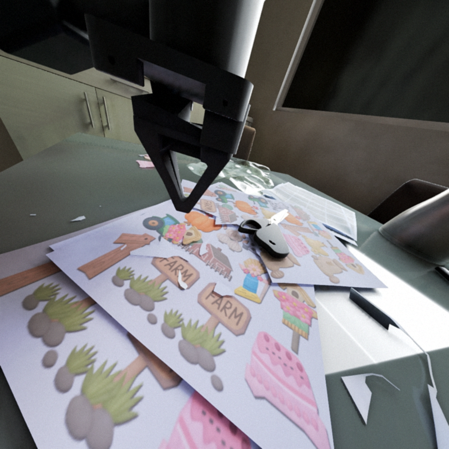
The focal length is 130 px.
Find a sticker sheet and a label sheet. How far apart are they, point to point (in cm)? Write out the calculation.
Sticker sheet: pixel (261, 363), depth: about 8.5 cm
Label sheet: pixel (329, 215), depth: about 35.6 cm
Difference across the image: about 27.8 cm
Depth difference = 35.6 - 8.5 = 27.1 cm
Total distance = sqrt(difference across the image^2 + depth difference^2) = sqrt(27.8^2 + 27.1^2) = 38.8 cm
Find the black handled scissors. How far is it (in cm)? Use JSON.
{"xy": [277, 246], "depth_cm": 16.7}
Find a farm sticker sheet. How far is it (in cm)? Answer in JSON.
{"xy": [331, 266], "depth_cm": 18.3}
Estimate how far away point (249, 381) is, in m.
0.077
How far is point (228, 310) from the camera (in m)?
0.105
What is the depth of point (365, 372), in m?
0.103
